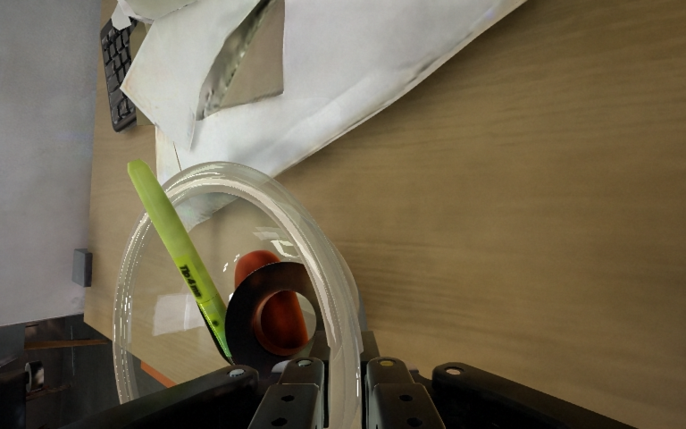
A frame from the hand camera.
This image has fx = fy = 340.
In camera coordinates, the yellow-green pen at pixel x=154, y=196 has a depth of 17.4 cm.
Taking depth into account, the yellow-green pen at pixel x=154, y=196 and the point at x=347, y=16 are 14.2 cm apart.
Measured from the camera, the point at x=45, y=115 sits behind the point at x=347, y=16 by 32.1 cm.
